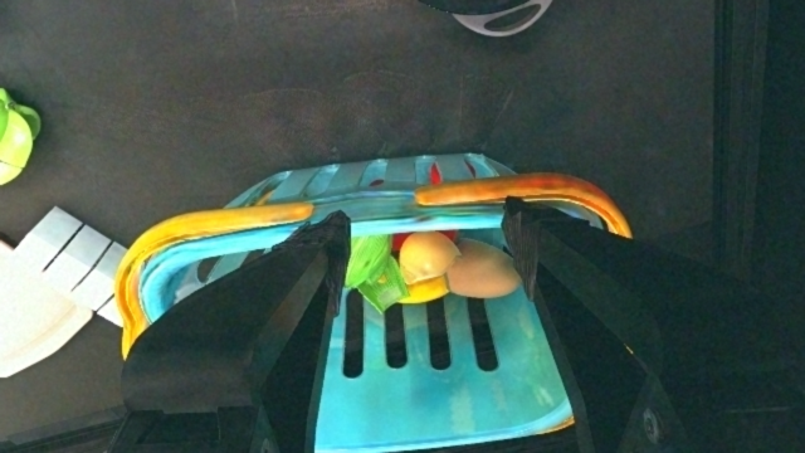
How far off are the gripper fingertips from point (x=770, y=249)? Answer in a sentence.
The gap from the gripper tips to point (x=770, y=249) is around 351 millimeters.
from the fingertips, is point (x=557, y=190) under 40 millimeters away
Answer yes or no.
No.
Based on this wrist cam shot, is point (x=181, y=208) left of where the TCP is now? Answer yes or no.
Yes.
